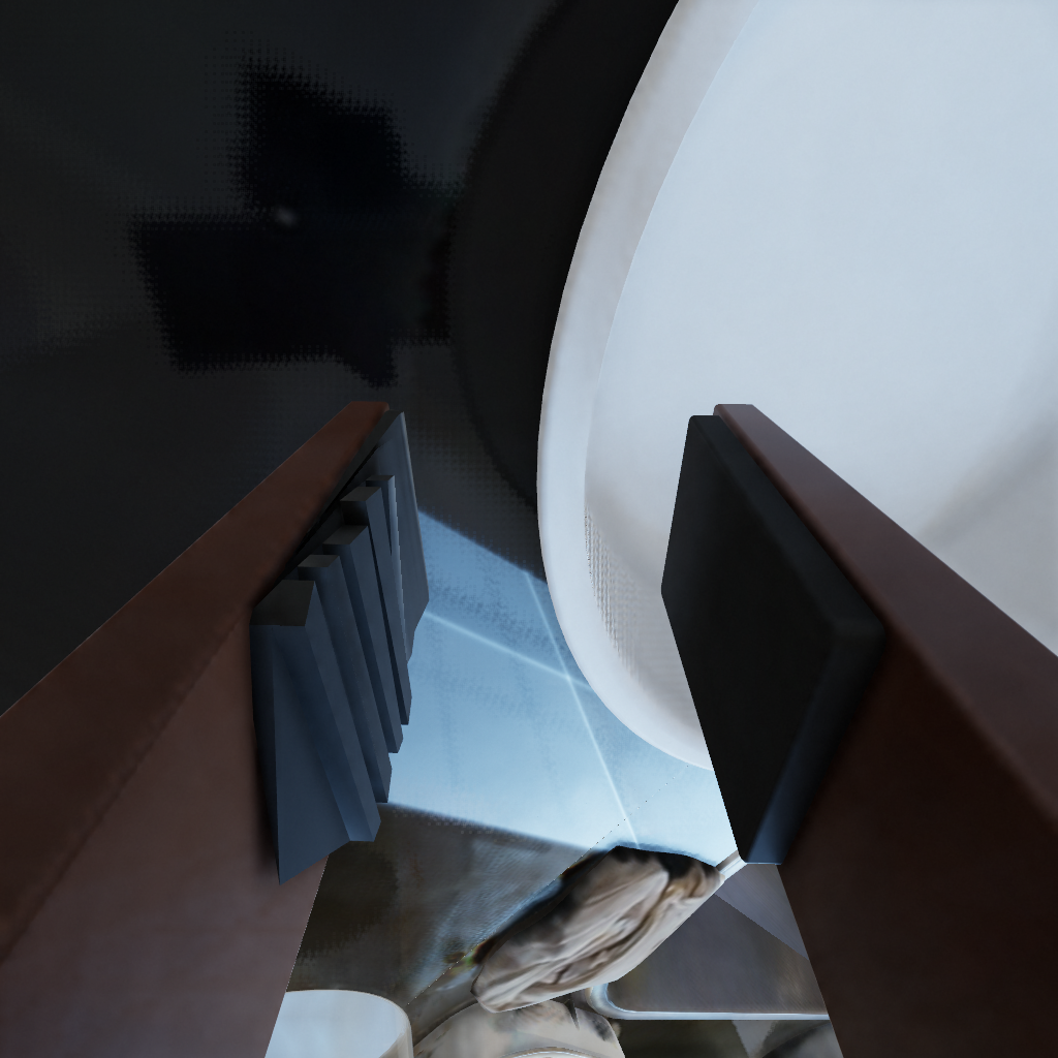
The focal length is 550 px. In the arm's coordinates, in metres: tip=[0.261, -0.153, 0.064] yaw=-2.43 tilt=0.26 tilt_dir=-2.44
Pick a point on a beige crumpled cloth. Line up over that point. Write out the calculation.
Beige crumpled cloth: at (634, 913)
Where the gripper would land: (539, 493)
Offset right in the picture ~ 0.057 m
Offset up in the picture ~ -0.238 m
Picture right, in the arm's axes = (cos(yaw), sin(yaw)) = (cos(-2.43), sin(-2.43)) = (-0.757, -0.653)
Picture up, in the arm's axes = (-sin(yaw), cos(yaw)) = (0.653, -0.757)
Move = offset right * picture right + offset up * picture up = 0.057 * (-0.757, -0.653) + (-0.238) * (0.653, -0.757) = (-0.199, 0.143) m
Target = tip + move = (0.261, -0.153) + (-0.199, 0.143) = (0.062, -0.010) m
Distance to move = sqrt((-0.199)**2 + 0.143**2) = 0.245 m
Lined up before the move (within 0.02 m)? 0.245 >= 0.02, so no
